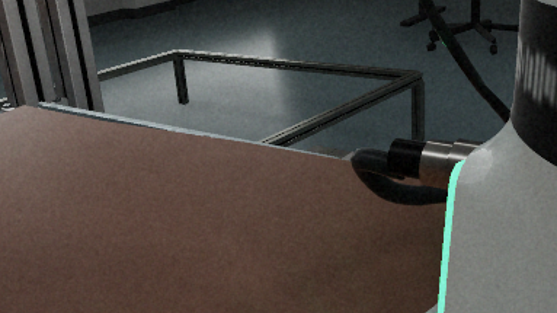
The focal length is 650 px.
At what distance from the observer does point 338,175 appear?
455 mm

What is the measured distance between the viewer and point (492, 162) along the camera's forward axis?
0.179m

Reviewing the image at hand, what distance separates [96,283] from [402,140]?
0.588 feet

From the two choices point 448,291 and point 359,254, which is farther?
point 359,254

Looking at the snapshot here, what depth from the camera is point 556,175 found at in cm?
14.7

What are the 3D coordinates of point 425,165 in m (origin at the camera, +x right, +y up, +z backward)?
(0.062, -0.004, -0.278)

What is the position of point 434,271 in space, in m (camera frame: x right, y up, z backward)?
(0.079, -0.058, -0.334)

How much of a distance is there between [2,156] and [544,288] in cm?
49.2

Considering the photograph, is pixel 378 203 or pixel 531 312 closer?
pixel 531 312

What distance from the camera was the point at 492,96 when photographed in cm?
30.8

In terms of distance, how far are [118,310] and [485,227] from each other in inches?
8.05

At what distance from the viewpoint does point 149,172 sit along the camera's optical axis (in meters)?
0.486

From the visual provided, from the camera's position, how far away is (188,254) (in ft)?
1.206

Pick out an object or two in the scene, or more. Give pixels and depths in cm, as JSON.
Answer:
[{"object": "thick black cable", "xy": [373, 162], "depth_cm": 30.1}]

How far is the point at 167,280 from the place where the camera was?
0.343 metres

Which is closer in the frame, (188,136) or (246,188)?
(246,188)

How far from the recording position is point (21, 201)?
1.486ft
